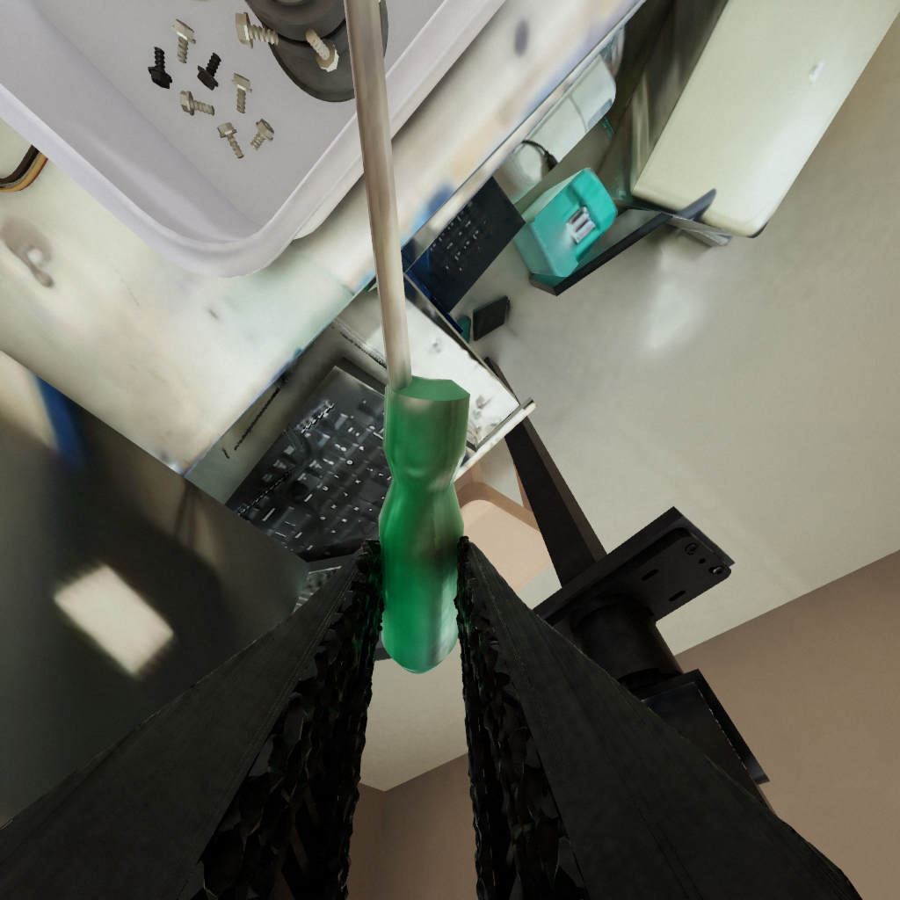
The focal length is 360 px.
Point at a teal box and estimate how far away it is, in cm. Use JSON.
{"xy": [558, 235], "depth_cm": 65.8}
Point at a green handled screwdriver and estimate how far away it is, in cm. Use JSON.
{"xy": [417, 402], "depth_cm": 7.2}
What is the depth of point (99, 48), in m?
0.138
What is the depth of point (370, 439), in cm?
30.4
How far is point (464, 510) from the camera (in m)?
0.699
